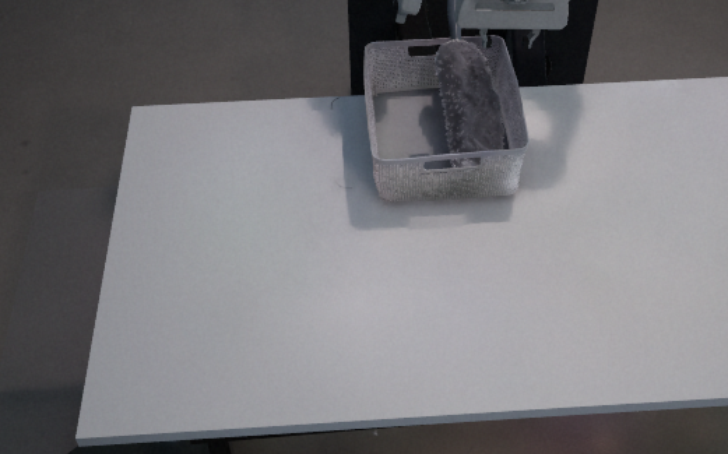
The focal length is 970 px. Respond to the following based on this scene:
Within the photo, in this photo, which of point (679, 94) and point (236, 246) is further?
point (679, 94)

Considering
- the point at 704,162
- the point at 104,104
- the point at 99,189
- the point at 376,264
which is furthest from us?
the point at 104,104

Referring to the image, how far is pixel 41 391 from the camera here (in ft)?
7.98

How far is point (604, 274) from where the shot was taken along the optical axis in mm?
1673

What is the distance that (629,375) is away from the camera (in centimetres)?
153.4

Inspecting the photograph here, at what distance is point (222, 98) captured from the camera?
10.442ft

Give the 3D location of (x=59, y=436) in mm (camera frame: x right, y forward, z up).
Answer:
(-730, 2345, -502)

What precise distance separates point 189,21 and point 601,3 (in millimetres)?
1493

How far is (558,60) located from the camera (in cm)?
259.9

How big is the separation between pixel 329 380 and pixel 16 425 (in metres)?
1.17

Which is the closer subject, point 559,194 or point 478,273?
point 478,273

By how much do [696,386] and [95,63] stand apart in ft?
8.02

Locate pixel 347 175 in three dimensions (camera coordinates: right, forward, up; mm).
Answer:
(-32, 1850, 99)

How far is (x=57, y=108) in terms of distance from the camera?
10.381ft

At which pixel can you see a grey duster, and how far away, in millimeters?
(467, 91), 1814 millimeters

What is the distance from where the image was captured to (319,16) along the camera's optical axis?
3484 mm

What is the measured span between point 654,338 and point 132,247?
35.93 inches

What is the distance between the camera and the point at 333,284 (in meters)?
1.67
